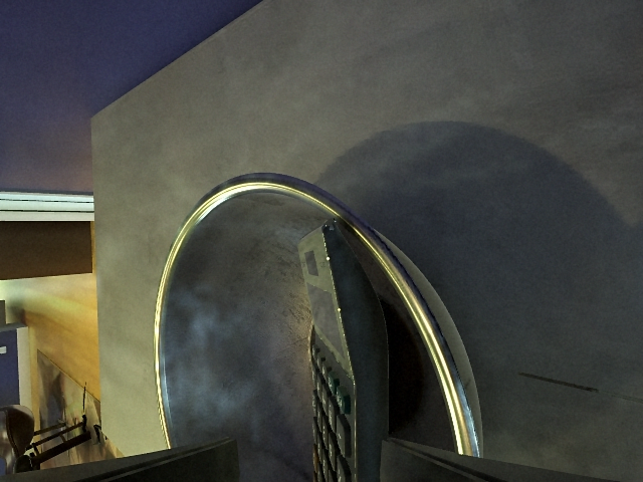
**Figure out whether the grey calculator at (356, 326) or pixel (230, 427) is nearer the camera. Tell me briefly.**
That would be the grey calculator at (356, 326).

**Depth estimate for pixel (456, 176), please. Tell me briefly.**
Somewhere near 180 millimeters.

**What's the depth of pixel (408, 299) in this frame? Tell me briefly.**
Its depth is about 112 millimeters.

